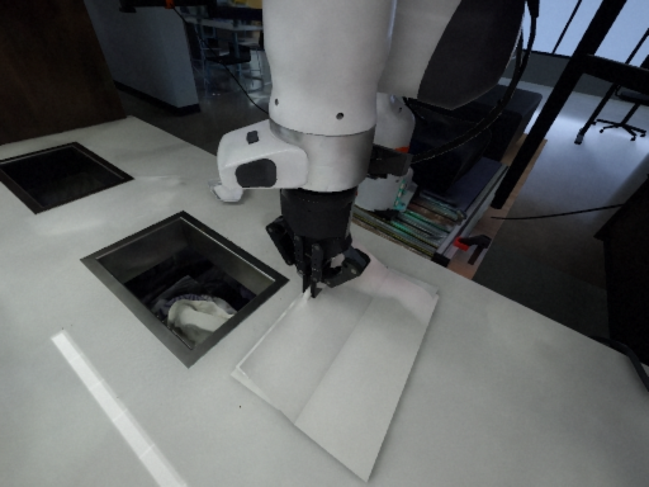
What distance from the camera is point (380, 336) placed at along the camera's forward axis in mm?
398

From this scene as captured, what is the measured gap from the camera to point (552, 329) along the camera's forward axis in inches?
17.30

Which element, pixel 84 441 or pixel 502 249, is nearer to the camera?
pixel 84 441

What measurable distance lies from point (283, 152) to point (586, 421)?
467 millimetres

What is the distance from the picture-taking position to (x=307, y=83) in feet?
0.595

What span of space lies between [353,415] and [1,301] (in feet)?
1.658

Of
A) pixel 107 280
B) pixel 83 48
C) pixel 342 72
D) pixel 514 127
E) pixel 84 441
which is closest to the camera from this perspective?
pixel 342 72

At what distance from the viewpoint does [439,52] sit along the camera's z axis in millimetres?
211

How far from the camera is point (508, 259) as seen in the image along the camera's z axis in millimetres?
1863

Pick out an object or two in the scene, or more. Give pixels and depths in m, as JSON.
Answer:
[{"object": "white paper sheet", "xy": [312, 364], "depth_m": 0.348}]

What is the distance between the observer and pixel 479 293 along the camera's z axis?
482mm

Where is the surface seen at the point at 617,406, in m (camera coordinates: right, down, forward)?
(0.372, 0.207, 0.360)

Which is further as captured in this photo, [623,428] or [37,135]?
[37,135]

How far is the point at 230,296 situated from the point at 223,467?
54.0cm

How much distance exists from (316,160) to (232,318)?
0.287 meters

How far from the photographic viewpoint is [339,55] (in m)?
0.168

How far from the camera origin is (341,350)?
37.6cm

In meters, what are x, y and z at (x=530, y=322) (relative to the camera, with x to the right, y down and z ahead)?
(0.323, 0.124, 0.445)
